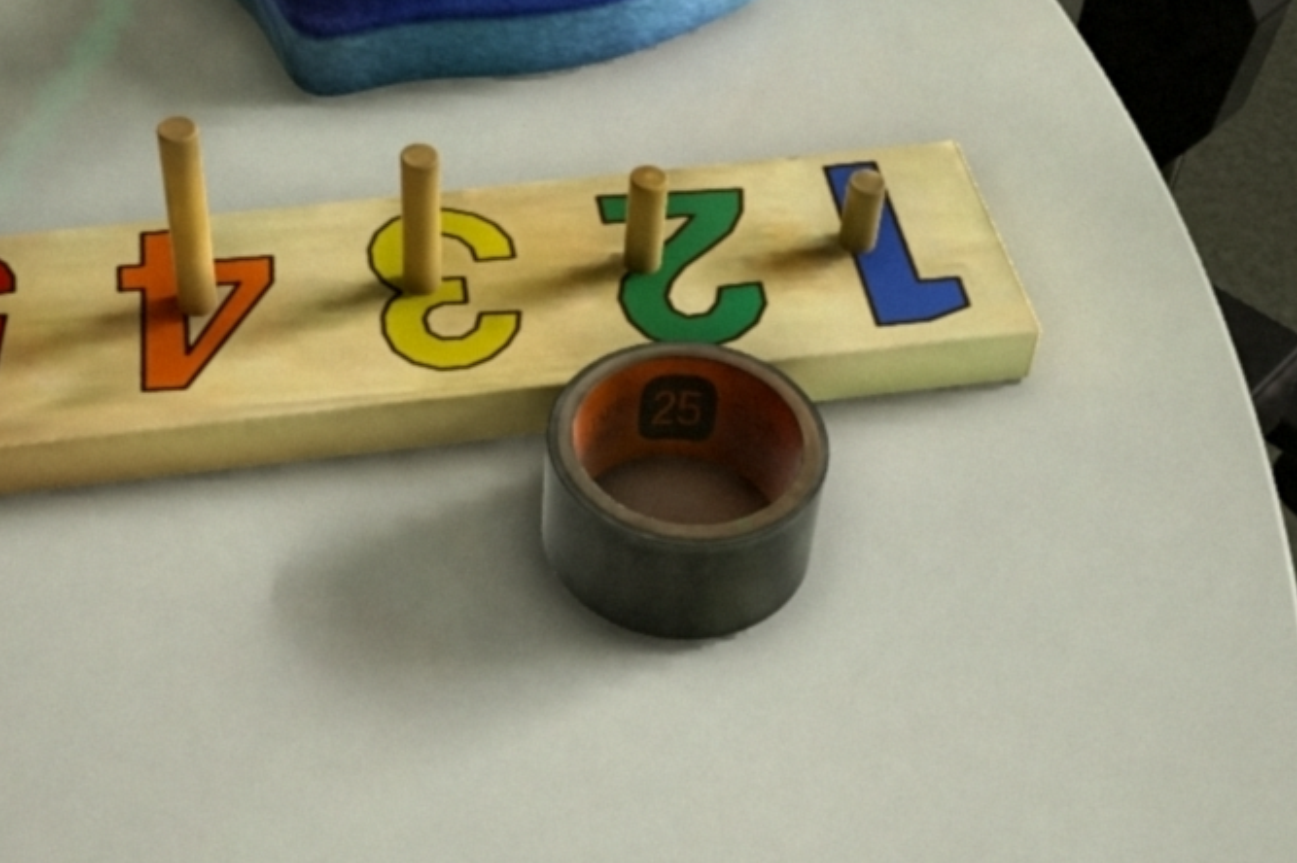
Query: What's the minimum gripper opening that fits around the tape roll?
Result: 4.5 cm
